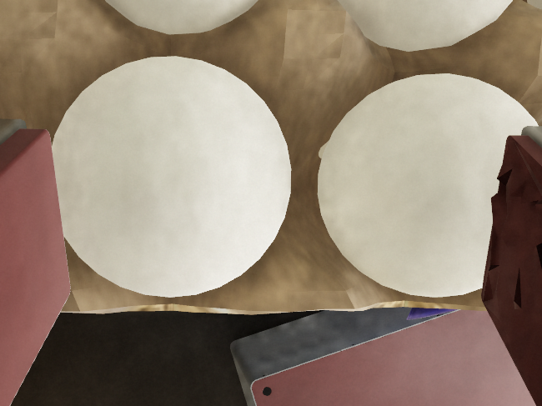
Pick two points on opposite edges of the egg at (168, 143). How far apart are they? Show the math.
Actual size: about 3.8 cm
Edge pixels: (157, 56), (189, 294)
Apparent size = sqrt((189 - 157)^2 + (294 - 56)^2) = 240 px
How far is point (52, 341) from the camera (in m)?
1.16
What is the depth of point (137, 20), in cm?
12.6
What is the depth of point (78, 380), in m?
1.17
